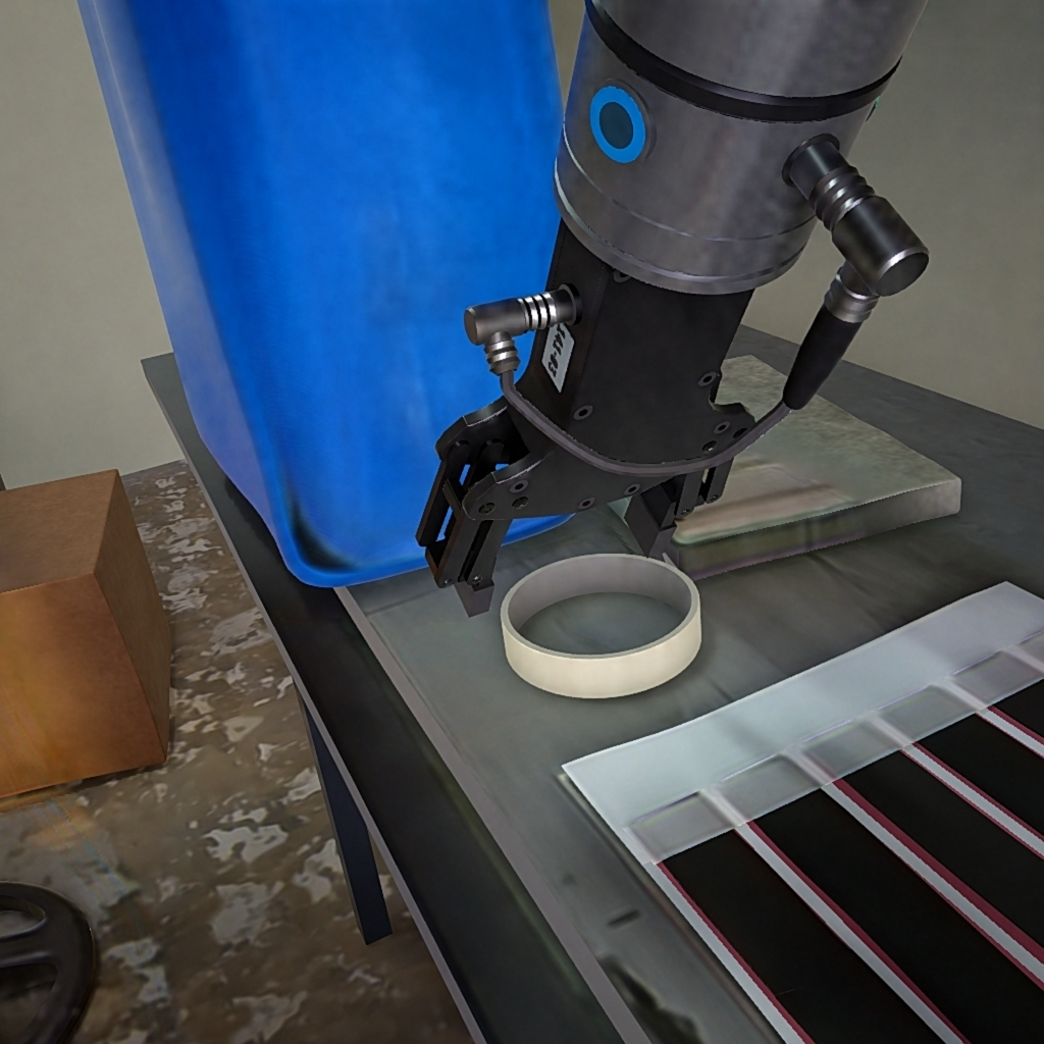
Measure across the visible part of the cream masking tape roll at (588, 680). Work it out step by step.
Physical size ~ 8.0 cm
Edge pixels: (503, 635), (700, 616)
Size in the image = sqrt((700 - 503)**2 + (635 - 616)**2) = 198 px
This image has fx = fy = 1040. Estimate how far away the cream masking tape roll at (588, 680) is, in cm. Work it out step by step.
Depth = focal length * physical size / size in the image = 1040 * 8.0 / 198 = 42.0 cm
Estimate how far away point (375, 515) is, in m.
0.479
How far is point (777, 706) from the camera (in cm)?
38.5
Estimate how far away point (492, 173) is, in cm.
42.8
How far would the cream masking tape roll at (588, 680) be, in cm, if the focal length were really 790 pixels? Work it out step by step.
Depth = focal length * physical size / size in the image = 790 * 8.0 / 198 = 31.9 cm
